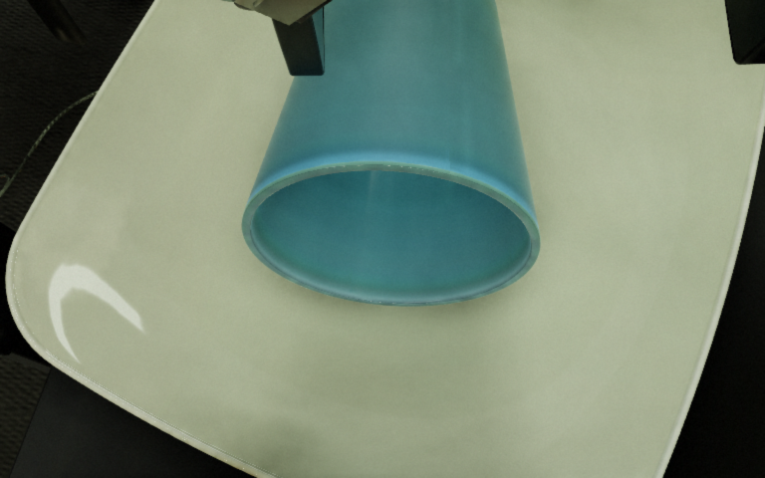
* **the point at 379,172 L/R of the gripper:** Left
* **required vertical fingertip shift to the point at 615,463, wrist frame:** Down: 92 millimetres
* **gripper advance to level with the point at 615,463:** 53 millimetres
* **lateral gap from the jaws to the point at 724,183:** Right: 75 millimetres
